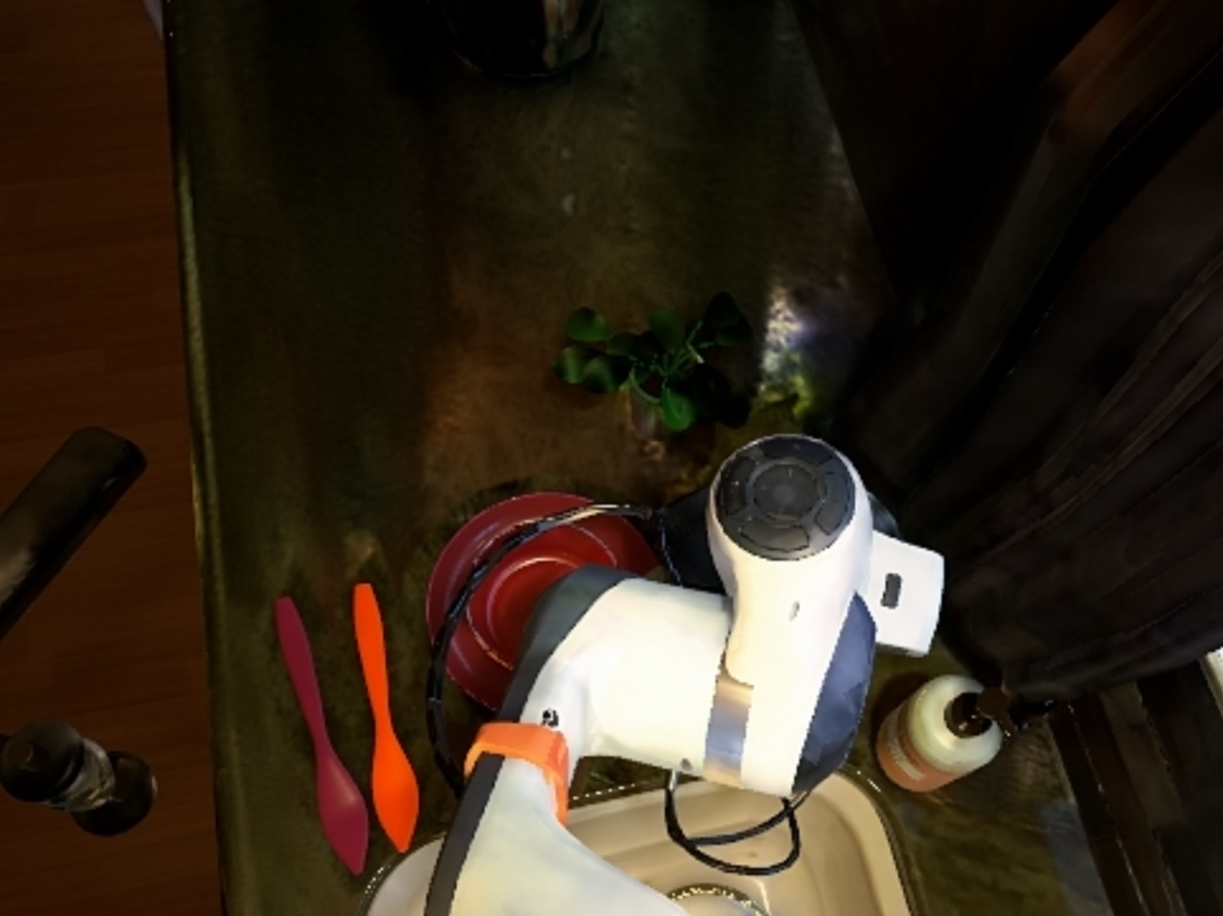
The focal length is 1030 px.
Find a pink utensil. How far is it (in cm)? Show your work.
Pixel: (341, 833)
Edges: (274, 605), (362, 871)
Size in the image = sqrt((362 - 274)^2 + (871 - 605)^2) = 280 px
True size: about 21.7 cm
Depth = focal length * true size / size in the image = 1030 * 21.7 / 280 = 79.8 cm
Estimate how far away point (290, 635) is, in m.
0.799
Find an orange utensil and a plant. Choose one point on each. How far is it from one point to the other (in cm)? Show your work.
Orange utensil: pixel (402, 792), depth: about 76.7 cm
Plant: pixel (660, 399), depth: about 84.1 cm
Gap across the image: about 35.8 cm
Depth gap = 84.1 - 76.7 = 7.4 cm
Straight-line distance = sqrt(gap across the image^2 + depth gap^2) = sqrt(35.8^2 + 7.4^2) = 36.6 cm
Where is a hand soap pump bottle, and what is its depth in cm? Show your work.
Pixel: (922, 747)
Edges: (916, 693), (959, 778)
Size in the image = sqrt((959 - 916)^2 + (778 - 693)^2) = 95 px
True size: about 6.8 cm
Depth = focal length * true size / size in the image = 1030 * 6.8 / 95 = 73.7 cm
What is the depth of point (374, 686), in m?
0.789
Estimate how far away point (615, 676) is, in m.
0.511
